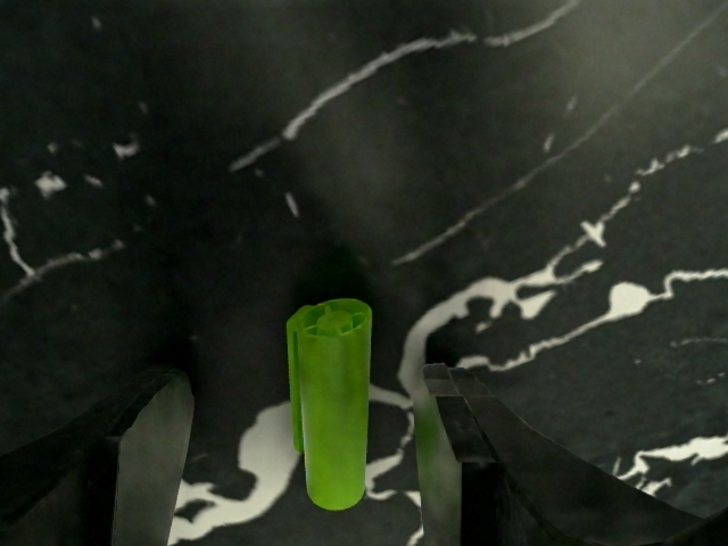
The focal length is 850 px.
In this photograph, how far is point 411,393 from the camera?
15.3 centimetres

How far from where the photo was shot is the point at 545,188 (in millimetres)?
130

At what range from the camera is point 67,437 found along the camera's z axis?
10.3 cm

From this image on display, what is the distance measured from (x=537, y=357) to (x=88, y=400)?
81mm

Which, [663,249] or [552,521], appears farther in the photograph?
[663,249]

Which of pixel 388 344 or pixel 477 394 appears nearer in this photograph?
pixel 477 394

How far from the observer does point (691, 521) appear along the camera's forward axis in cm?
7.5

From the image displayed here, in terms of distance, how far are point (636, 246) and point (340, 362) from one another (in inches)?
2.00

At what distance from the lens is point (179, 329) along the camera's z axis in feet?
0.47

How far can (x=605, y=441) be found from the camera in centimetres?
16.1

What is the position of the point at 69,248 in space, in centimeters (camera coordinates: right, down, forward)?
(-4.7, -0.4, 13.5)

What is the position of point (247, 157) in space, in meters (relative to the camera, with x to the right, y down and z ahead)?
(-0.017, -0.017, 0.126)

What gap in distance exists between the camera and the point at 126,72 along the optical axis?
11.9 centimetres

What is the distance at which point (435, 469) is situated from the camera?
121mm

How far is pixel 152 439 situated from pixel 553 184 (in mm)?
70

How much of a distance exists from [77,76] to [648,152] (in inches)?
3.29

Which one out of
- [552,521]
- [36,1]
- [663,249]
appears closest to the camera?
[552,521]
